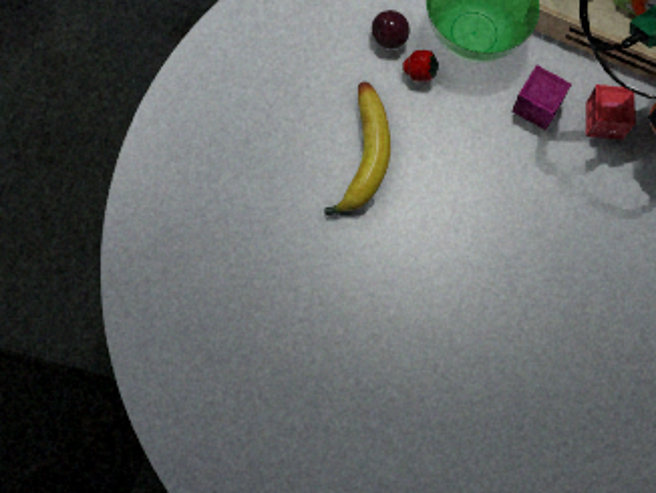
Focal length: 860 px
Estimate the distance between the camera and the spot at pixel [3, 431]. Round it.

69 inches

The spot at pixel [266, 423] is how far from the camera? Round it.

40 inches

How distant is the magenta cube at [534, 105] from the yellow banana at [375, 111]? Round it.

8 inches

The magenta cube at [534, 105] is how far from the camera? Round it.

43 inches

How far is the yellow banana at [375, 111] from me, looking through this camera? Round it.

43 inches

